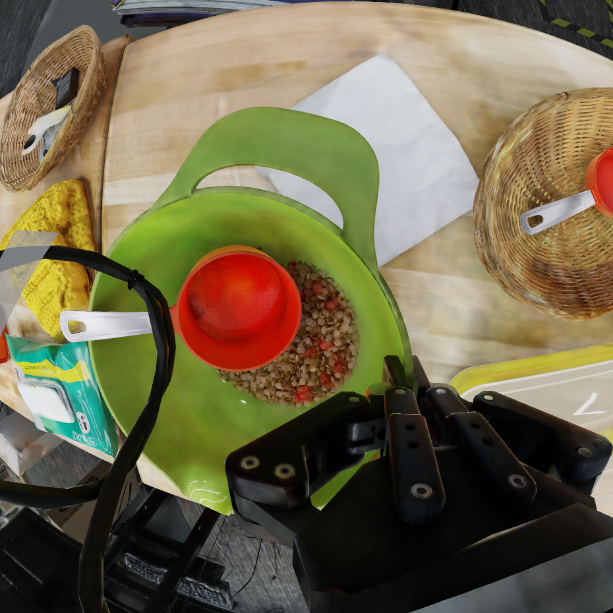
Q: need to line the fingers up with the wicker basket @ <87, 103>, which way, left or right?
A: left
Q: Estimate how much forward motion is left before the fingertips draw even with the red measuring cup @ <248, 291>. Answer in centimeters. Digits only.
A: 5.4
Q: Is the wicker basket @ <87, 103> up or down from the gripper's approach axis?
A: up
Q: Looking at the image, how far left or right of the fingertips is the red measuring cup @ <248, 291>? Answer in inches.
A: 3.6 left
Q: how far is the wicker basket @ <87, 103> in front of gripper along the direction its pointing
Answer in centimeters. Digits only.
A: 13.0
